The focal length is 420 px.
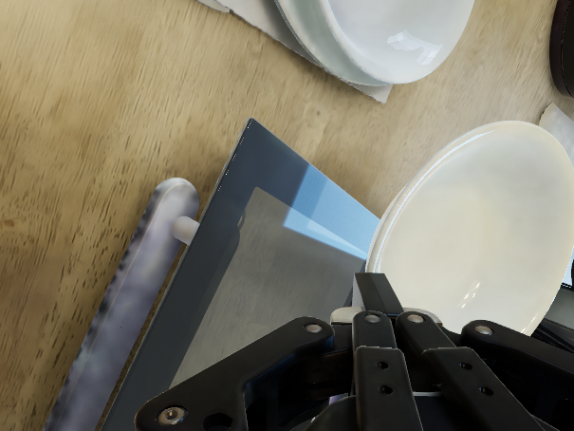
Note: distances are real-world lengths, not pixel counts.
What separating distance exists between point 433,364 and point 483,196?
154 millimetres

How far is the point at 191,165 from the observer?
0.26m

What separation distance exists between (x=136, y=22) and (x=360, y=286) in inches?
6.95

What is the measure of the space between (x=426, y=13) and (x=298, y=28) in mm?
106

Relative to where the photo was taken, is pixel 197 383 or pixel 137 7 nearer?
pixel 197 383

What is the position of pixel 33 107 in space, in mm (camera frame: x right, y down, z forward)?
(-119, -49, 214)

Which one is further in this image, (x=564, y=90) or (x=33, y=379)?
(x=564, y=90)

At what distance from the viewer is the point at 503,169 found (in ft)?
0.69

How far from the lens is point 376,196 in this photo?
0.35 metres

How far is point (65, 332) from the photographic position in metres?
0.24

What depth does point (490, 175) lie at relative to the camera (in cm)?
21.6

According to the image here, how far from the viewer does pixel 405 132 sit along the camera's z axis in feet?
1.15

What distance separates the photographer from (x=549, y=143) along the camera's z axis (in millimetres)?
191

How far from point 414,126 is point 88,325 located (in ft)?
0.92

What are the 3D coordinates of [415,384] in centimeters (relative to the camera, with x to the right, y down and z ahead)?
(3.4, 4.6, 10.7)

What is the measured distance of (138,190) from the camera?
246 mm

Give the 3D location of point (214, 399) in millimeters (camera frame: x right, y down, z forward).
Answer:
(-15, 40, 87)

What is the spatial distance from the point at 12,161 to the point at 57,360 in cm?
11.1

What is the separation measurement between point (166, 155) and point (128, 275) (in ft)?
0.24

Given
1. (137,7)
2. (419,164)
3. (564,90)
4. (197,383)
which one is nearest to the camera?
(197,383)

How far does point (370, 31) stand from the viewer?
0.966ft

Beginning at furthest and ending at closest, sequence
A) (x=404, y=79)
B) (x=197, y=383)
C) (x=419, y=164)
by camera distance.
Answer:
(x=419, y=164)
(x=404, y=79)
(x=197, y=383)
